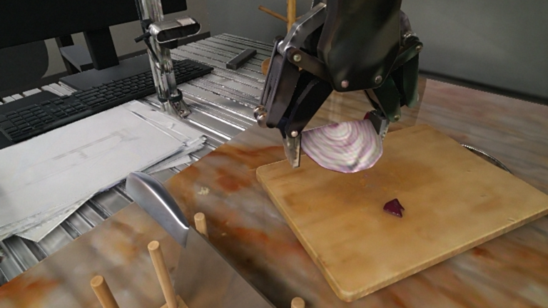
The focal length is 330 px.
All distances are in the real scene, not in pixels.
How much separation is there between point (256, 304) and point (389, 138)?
0.401 metres

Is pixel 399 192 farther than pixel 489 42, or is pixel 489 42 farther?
pixel 489 42

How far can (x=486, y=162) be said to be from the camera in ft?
1.626

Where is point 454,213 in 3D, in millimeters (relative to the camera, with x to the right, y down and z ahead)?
(225, 74, 409)

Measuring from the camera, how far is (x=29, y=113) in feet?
2.083

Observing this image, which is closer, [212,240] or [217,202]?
[212,240]

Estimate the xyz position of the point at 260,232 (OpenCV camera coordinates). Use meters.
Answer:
(-0.016, 0.098, 0.406)

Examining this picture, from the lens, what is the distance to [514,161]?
525mm

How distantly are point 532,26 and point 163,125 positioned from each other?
75.7cm

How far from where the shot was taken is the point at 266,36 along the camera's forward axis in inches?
42.86

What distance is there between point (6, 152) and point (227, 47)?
2.210 feet

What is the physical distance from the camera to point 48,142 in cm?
55.6

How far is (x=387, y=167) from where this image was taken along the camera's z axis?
48.9 cm

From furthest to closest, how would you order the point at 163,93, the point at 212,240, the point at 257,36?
1. the point at 257,36
2. the point at 163,93
3. the point at 212,240

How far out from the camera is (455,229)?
38.7 centimetres

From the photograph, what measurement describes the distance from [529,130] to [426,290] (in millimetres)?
450

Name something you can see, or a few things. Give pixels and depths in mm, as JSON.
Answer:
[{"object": "wooden rack", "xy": [157, 249], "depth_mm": 257}, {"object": "white paper sheets", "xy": [38, 215], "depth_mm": 411}, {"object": "silver kitchen knife", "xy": [199, 266], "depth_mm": 288}, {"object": "red onion", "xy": [333, 140], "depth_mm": 295}, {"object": "wooden cutting board", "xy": [349, 229], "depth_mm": 389}, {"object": "keyboard", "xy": [37, 120], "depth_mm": 607}]

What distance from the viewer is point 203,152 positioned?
0.553 meters
